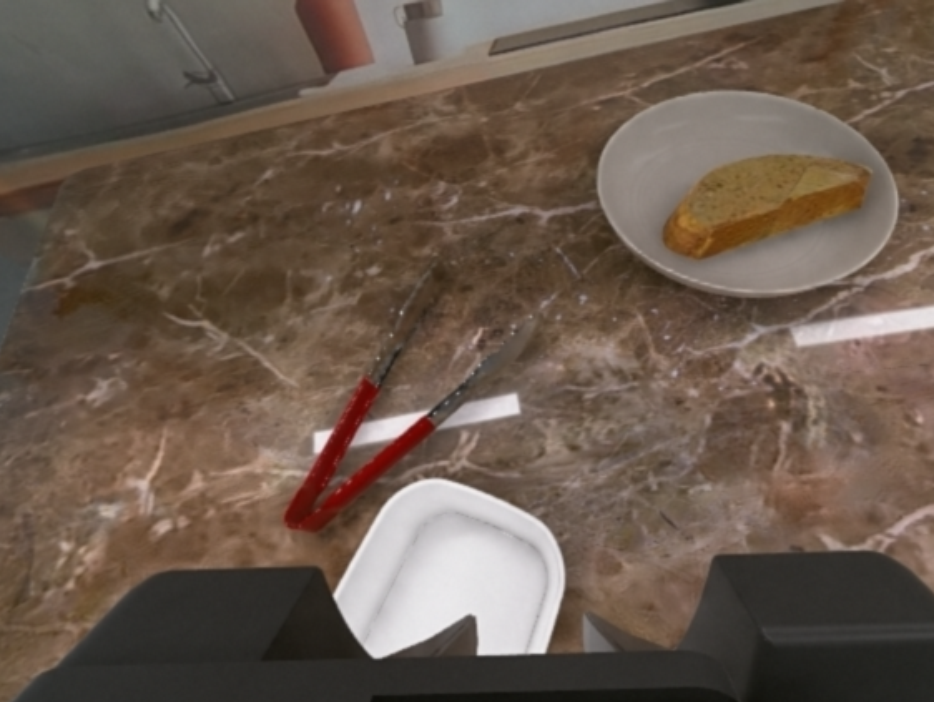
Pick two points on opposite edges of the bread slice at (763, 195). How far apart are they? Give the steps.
Physical size: about 7.3 cm
Opposite edges: (752, 158), (776, 234)
Apparent size = sqrt((776 - 752)^2 + (234 - 158)^2) = 80 px
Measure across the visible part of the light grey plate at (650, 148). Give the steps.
Physical size: about 25.0 cm
Opposite edges: (598, 194), (897, 194)
Apparent size = 897 - 598 = 299 px
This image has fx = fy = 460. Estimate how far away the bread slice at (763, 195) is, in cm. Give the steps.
Distance from the camera = focal length * physical size / apparent size = 460 * 7.3 / 80 = 42.0 cm
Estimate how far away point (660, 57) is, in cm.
56.1
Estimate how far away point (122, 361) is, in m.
0.413
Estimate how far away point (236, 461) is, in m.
0.358
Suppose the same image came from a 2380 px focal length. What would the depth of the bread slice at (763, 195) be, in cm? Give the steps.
Distance from the camera = focal length * physical size / apparent size = 2380 * 7.3 / 80 = 217.2 cm
